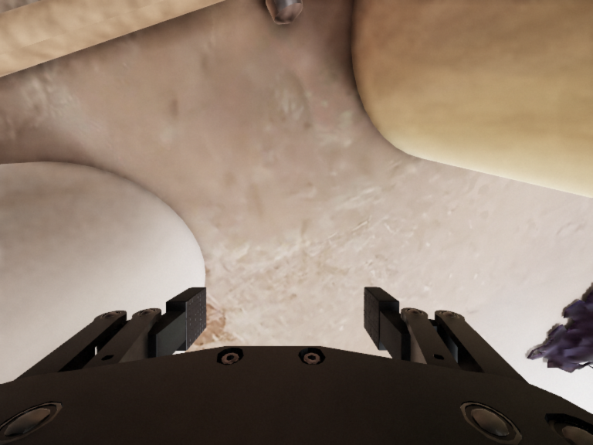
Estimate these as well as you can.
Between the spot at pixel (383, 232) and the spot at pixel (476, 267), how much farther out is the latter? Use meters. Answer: About 0.048 m
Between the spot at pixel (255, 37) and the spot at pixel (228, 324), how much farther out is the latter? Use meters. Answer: About 0.115 m
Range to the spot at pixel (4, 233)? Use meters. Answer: About 0.097 m
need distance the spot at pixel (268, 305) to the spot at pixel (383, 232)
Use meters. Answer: About 0.183 m
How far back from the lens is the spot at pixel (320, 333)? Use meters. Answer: About 0.325 m
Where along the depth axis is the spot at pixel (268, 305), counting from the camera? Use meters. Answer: About 0.290 m
